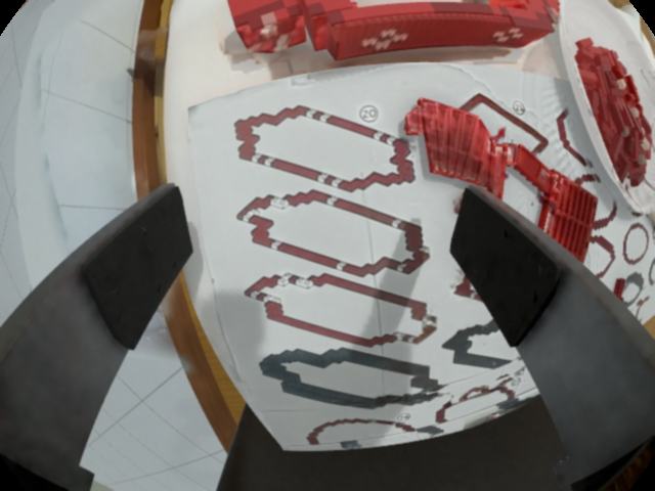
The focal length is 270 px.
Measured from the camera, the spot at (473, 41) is 3.4 in away.
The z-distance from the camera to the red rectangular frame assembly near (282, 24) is 2.9 in.
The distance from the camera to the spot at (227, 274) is 4.4 in.
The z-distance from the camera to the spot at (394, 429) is 5.2 in.
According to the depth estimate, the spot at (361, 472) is 7.7 in from the camera.
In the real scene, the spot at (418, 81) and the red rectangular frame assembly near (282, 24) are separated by 2.4 in, point to point.
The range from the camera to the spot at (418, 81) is 3.8 in.
